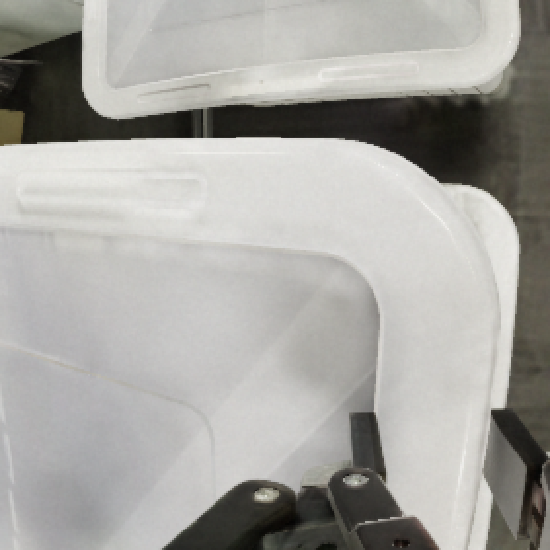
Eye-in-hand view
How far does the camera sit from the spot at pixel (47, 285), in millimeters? 224mm
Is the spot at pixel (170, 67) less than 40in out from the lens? Yep
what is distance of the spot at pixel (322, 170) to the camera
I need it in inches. 6.0in
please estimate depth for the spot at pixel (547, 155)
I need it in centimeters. 69.8cm
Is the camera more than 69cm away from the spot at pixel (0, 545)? Nope
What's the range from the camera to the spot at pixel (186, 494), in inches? 8.1in
